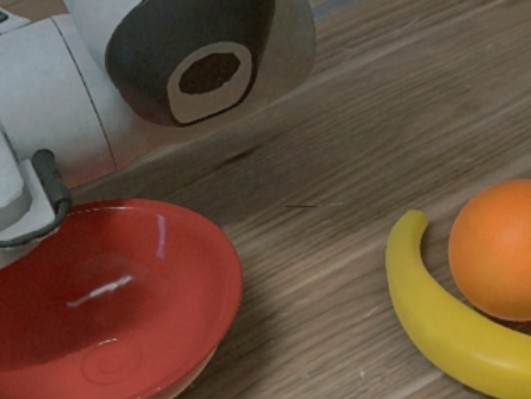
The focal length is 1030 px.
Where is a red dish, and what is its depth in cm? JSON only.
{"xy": [3, 343], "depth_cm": 56.6}
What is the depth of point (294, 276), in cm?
61.3
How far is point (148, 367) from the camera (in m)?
0.563
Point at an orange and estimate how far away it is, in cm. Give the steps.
Location: (510, 248)
Edges: (521, 179), (521, 320)
Apparent span = 320 - 179 = 141 px
Real span: about 7.4 cm
Depth = focal length * real span / apparent span = 1030 * 7.4 / 141 = 54.1 cm
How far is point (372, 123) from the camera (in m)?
0.712
